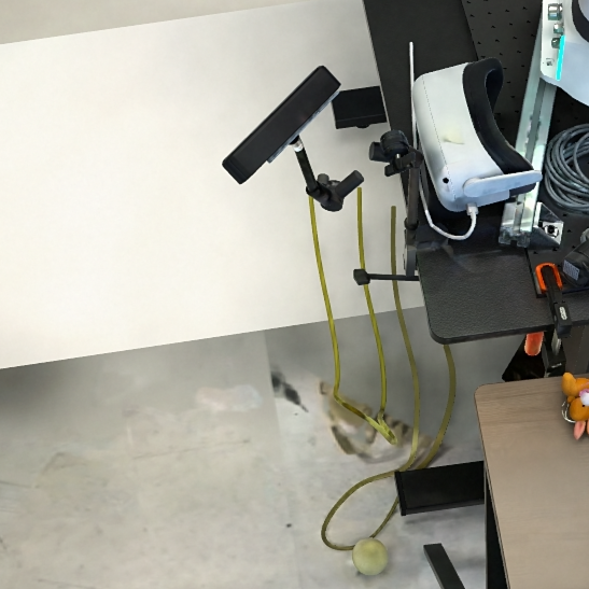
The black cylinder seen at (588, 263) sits 7 feet from the camera.
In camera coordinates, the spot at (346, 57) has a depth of 11 feet.
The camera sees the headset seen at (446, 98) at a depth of 7 feet.
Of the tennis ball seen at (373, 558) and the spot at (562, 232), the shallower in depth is the spot at (562, 232).
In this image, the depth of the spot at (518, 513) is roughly 7 feet.
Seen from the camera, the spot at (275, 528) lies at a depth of 9 feet.
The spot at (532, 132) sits 7 feet from the camera.
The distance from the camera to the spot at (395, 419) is 9 feet.
